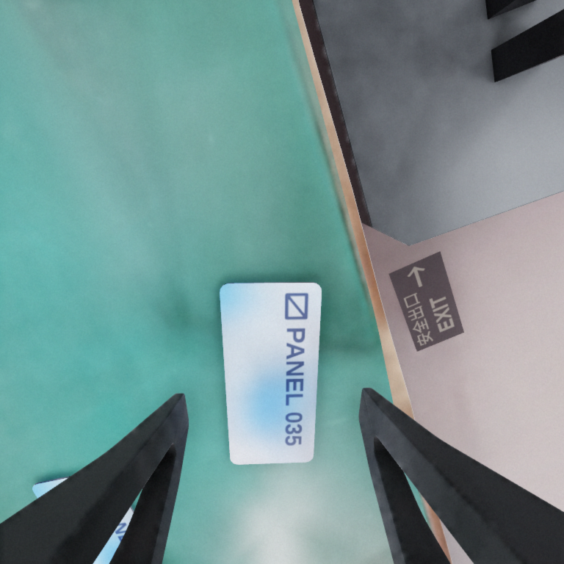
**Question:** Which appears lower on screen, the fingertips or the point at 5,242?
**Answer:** In the picture, the fingertips appear lower than the point at 5,242.

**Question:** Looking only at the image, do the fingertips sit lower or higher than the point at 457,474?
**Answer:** The fingertips are higher in the image.

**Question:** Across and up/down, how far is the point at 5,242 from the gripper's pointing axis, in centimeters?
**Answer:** Shift 8.8 centimeters to the left and 5.1 centimeters up.

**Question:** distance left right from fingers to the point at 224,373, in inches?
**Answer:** That's 0.8 inches to the left.

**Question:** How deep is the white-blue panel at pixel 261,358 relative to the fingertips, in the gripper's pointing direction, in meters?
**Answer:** 0.017 meters more.

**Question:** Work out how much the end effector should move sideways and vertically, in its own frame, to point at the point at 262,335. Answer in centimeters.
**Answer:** The alignment correction needed for the point at 262,335 in the gripper's frame is 0.4 centimeters to the left and 1.6 centimeters up.

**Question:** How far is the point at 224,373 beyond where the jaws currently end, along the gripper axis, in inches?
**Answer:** 0.7 inches forward.

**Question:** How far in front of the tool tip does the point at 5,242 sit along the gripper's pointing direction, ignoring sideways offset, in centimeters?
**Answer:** Estimated 2.3 centimeters.

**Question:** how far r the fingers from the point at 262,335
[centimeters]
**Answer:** 2.4 centimeters, roughly.

